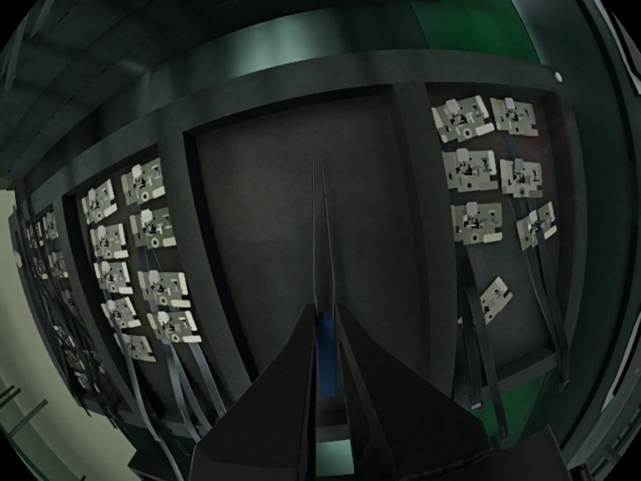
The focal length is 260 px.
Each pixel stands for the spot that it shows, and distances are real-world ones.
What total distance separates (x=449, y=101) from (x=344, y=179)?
7.1 cm

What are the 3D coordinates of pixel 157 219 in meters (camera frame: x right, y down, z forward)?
(-0.091, -0.012, 0.122)

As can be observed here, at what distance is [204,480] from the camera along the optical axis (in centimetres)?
2.5

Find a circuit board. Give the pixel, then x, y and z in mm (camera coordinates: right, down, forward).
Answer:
(471, 166), at (78, -38, 113)

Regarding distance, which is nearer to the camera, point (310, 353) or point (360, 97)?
point (310, 353)

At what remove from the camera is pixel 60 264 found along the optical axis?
13.1 centimetres

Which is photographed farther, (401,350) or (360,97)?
(401,350)

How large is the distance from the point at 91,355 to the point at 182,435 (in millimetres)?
107

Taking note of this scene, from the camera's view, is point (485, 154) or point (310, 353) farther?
point (485, 154)

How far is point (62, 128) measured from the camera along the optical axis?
119mm

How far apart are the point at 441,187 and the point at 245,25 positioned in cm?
15.1

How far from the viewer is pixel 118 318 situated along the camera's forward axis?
135 mm

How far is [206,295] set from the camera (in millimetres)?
117

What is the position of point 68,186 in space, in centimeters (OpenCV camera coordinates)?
(-16.7, -3.6, 10.8)

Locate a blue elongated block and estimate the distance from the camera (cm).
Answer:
(326, 352), 10.6 cm

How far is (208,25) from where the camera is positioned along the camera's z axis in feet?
0.34

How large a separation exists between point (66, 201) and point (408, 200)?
221 millimetres

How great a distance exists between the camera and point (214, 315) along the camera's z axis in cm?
11.9

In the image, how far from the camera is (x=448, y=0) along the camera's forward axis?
0.356ft
